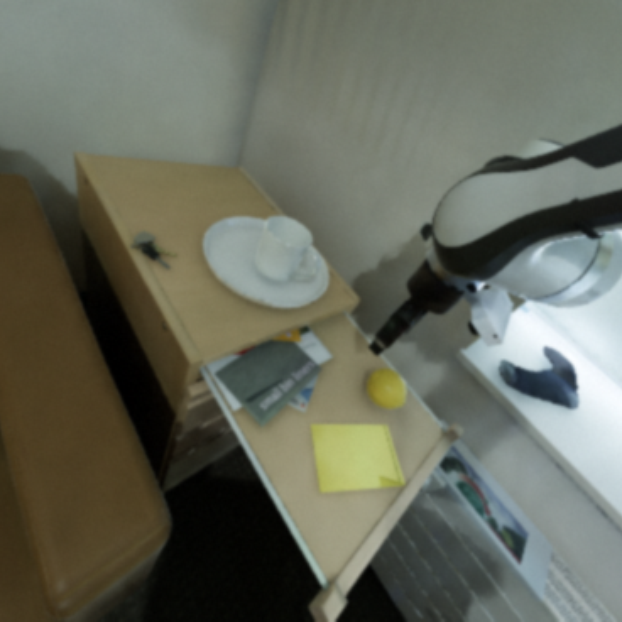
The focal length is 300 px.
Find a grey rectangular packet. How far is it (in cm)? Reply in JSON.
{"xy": [276, 384], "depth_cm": 48.6}
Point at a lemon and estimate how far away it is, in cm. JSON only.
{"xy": [392, 394], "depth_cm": 51.4}
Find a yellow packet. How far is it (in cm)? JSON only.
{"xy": [359, 453], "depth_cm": 47.1}
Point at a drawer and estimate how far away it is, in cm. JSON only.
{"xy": [340, 551], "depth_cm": 37.5}
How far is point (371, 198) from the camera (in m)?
0.731
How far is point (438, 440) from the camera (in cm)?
56.1
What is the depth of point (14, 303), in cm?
40.9
